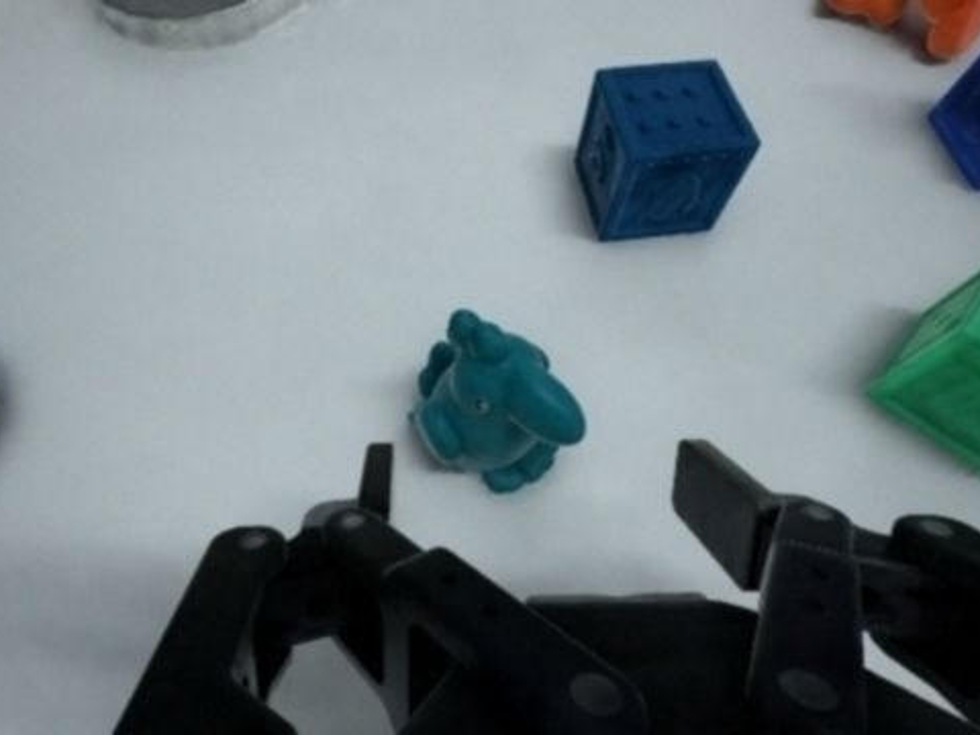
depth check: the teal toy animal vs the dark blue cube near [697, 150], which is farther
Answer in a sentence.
The dark blue cube sits farther back.
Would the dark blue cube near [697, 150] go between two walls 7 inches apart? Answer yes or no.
Yes.
